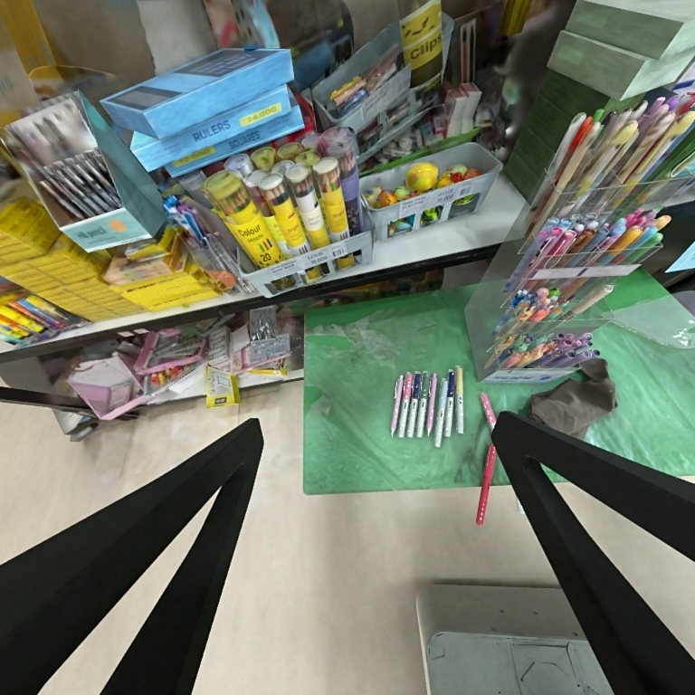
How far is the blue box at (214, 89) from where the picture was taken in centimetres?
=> 27.7
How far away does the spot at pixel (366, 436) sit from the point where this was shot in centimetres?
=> 46.8
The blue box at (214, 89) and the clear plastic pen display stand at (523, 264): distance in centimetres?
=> 47.7
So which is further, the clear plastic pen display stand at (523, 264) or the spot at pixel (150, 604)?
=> spot at pixel (150, 604)
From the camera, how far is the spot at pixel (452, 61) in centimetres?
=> 48.3
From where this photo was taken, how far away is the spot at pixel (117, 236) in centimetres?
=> 36.1
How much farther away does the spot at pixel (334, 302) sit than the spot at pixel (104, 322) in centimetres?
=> 42.5
